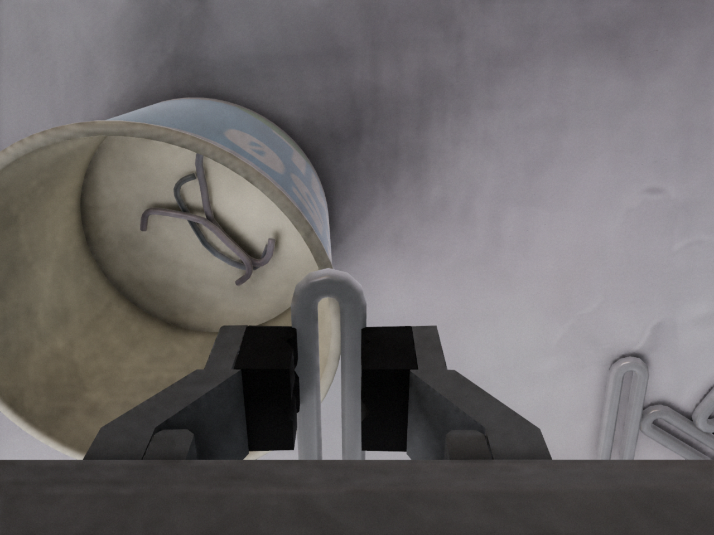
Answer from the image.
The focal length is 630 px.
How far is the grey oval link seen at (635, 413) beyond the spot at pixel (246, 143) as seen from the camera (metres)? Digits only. 0.083
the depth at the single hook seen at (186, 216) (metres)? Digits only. 0.200
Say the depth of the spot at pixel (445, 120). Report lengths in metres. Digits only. 0.197
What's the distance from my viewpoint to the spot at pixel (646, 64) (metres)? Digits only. 0.189
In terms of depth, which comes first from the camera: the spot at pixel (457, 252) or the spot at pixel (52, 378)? spot at pixel (52, 378)
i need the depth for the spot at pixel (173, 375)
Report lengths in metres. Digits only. 0.201
